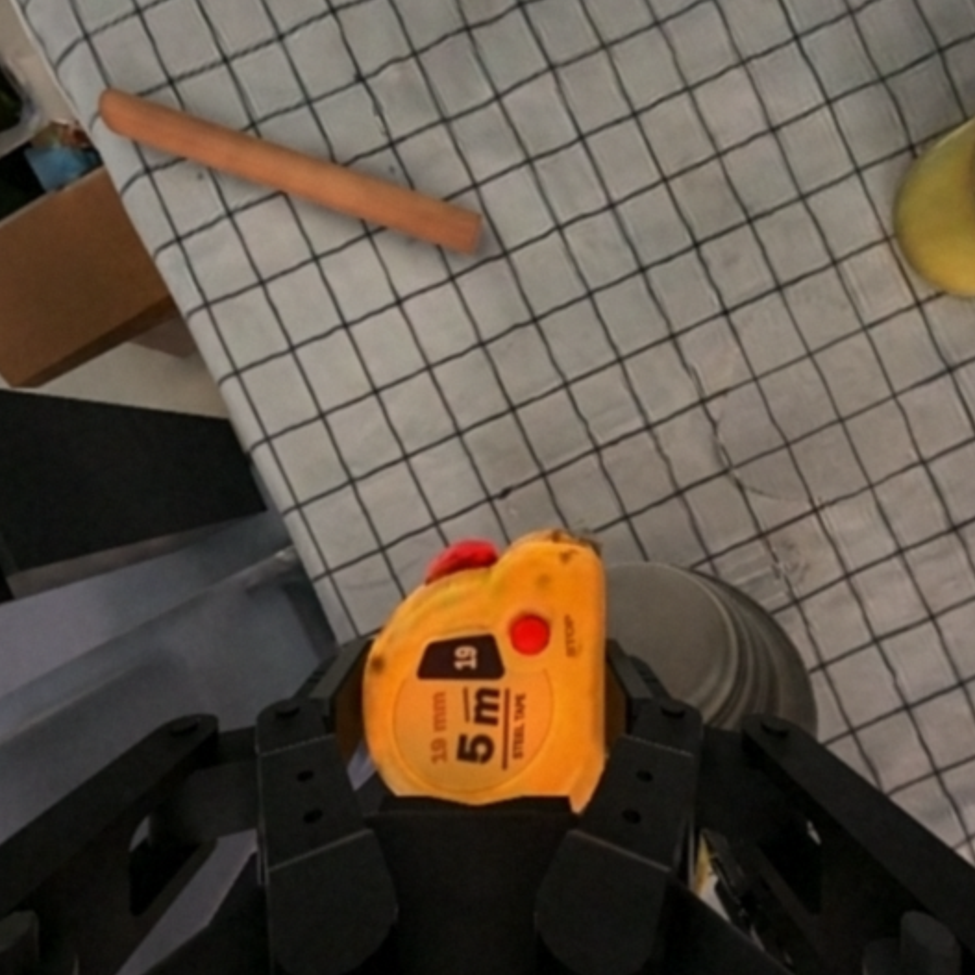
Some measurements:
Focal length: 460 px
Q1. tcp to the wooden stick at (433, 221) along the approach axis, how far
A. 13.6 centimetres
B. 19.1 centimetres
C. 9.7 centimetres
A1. A.

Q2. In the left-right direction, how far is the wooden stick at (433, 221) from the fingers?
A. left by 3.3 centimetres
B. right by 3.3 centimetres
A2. A.

